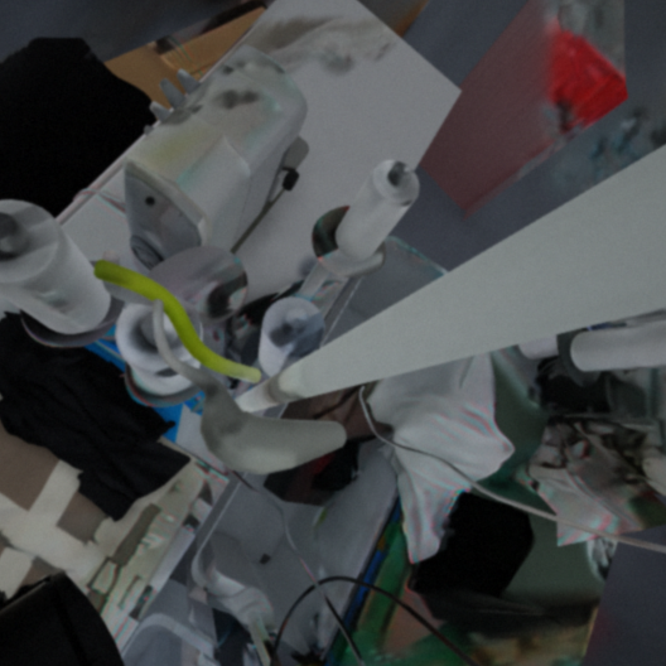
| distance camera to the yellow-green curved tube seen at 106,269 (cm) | 16 |
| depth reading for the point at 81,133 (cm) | 78 |
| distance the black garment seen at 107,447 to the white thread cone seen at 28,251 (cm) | 36 |
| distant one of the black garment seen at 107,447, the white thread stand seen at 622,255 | black garment |
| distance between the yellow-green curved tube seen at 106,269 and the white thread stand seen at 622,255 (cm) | 19 |
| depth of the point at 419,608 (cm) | 64 |
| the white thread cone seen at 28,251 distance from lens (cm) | 25 |
